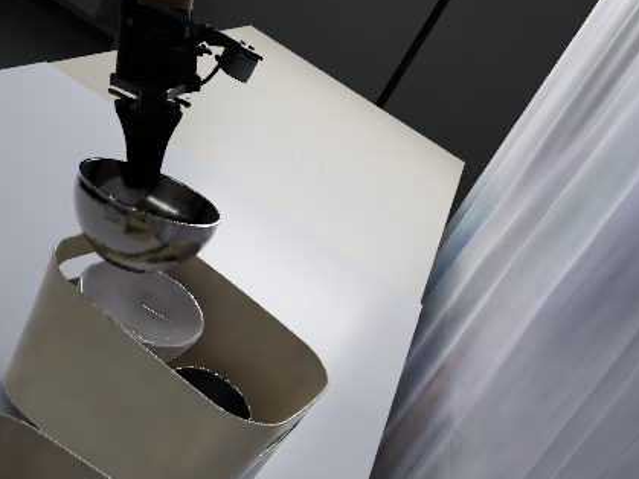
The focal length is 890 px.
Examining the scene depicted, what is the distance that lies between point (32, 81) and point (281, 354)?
78.2cm

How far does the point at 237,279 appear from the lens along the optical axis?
1194 millimetres

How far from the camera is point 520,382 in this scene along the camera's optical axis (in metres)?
0.885

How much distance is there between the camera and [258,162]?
164.8 centimetres

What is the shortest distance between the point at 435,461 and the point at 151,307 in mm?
400

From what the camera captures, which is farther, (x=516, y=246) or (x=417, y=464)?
(x=516, y=246)

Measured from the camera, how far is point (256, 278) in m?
1.229

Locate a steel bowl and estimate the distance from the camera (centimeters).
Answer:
(141, 225), 66.6 centimeters

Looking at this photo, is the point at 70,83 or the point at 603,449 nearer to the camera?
the point at 603,449

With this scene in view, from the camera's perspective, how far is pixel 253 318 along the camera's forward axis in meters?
0.840

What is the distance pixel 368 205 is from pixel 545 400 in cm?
102.6

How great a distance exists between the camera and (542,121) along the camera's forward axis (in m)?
1.871

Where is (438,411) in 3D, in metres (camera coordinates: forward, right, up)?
(1.161, 0.155, -0.224)

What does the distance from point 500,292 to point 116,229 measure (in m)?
0.669

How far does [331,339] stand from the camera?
3.916 feet

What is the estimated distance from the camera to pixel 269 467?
886 millimetres

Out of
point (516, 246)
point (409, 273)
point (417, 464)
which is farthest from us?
point (409, 273)

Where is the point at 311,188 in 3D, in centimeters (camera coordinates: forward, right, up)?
(168.4, -1.4, 9.6)
